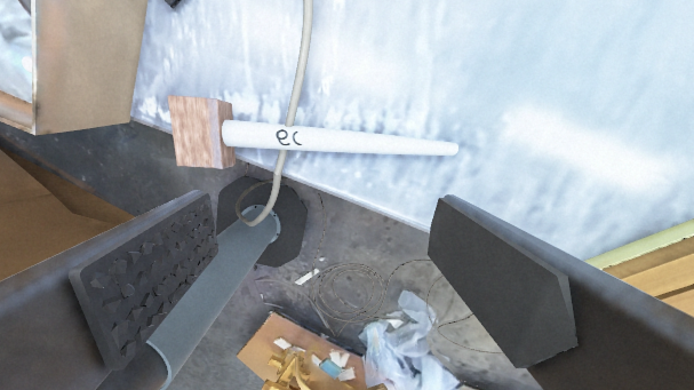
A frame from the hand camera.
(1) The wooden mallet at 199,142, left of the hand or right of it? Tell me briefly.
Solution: The wooden mallet at 199,142 lies to the gripper's left.
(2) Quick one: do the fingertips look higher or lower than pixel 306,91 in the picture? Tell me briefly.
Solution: The fingertips are lower in the picture.
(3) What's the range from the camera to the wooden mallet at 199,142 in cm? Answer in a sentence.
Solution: The wooden mallet at 199,142 appears at a camera distance of 31.8 centimetres.
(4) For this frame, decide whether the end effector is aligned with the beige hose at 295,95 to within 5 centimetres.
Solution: Nope.
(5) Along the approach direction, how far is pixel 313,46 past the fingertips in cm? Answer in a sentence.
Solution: In the pointing direction, the distance still to close between the jaws and pixel 313,46 is 29.5 centimetres.
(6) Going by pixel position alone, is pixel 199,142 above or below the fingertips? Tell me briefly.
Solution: In the picture, pixel 199,142 is above the fingertips.
